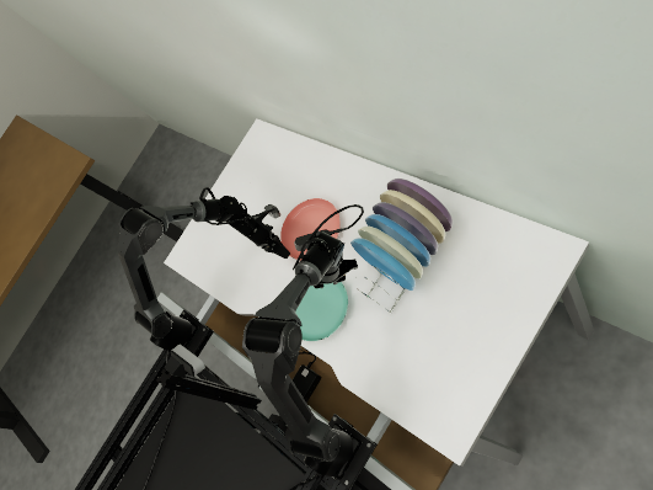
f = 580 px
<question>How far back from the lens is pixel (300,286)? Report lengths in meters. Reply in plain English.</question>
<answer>Looks like 1.12 m.</answer>
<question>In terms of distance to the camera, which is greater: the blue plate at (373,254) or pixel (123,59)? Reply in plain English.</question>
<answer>pixel (123,59)</answer>
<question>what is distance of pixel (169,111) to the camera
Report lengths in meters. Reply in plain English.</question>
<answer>Roughly 2.90 m.</answer>
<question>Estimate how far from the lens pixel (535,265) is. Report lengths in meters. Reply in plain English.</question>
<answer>Somewhere near 1.39 m.</answer>
